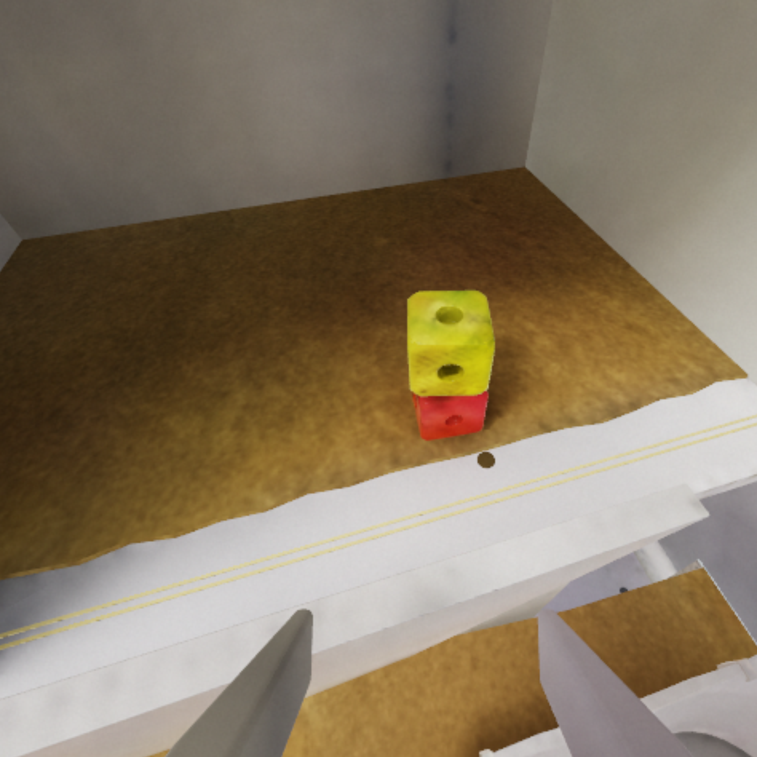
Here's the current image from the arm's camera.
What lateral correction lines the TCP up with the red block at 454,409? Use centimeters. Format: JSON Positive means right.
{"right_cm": 1.5}
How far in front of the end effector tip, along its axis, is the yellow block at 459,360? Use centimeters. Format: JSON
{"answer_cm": 5.4}
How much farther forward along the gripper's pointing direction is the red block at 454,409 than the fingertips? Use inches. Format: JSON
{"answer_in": 3.2}
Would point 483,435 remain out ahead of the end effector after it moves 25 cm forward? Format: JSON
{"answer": false}
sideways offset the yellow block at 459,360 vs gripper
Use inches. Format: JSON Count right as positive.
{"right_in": 0.6}
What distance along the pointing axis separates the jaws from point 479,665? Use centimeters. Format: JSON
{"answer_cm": 25.4}
